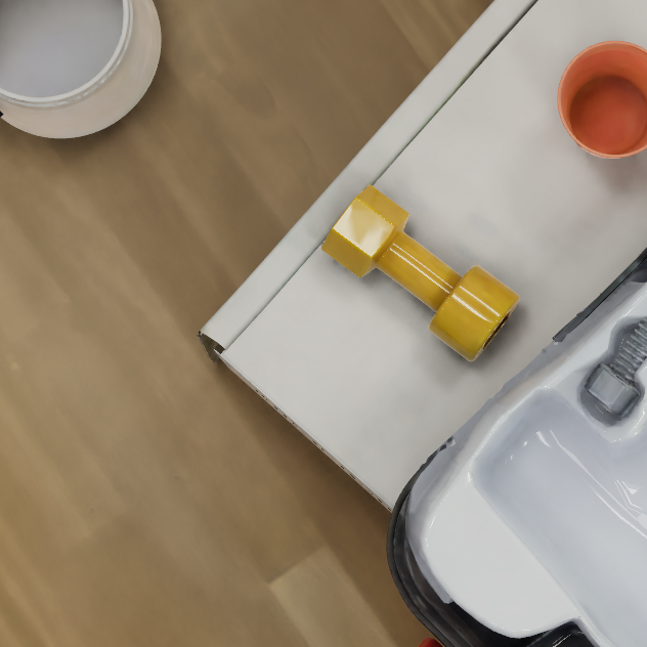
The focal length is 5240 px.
**Question:** So how far away from us is the grey toy screw at (x=618, y=392) in this picture, in m? A rough figure will do. Reply in plain English.
**Answer:** Estimated at 1.8 metres.

**Question:** distance camera the point at (x=148, y=408)
I need it in m. A rough figure will do. Reply in plain English.
**Answer:** That's 2.0 metres.

**Question:** Tell me the distance from the viewpoint to the orange cup at (x=605, y=97). I need it in m. A rough figure will do. Reply in plain English.
**Answer:** About 1.8 metres from the camera.

**Question:** Estimate the distance between the camera and the point at (x=461, y=297). I need it in m. A rough figure will do. Reply in plain English.
**Answer:** The camera is 1.8 metres from the point at (x=461, y=297).

**Question:** Between the point at (x=148, y=408) and the orange cup at (x=605, y=97), what's the distance, in m? A rough figure will do. Reply in plain English.
**Answer:** ~0.2 metres

